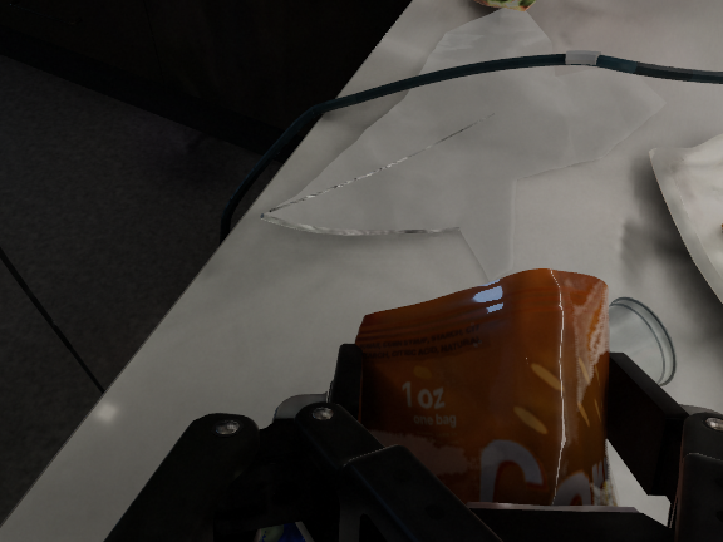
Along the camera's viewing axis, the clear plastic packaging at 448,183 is 13.8 inches out.
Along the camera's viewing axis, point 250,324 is 11.4 inches out.
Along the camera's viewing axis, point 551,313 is 4.4 inches out.
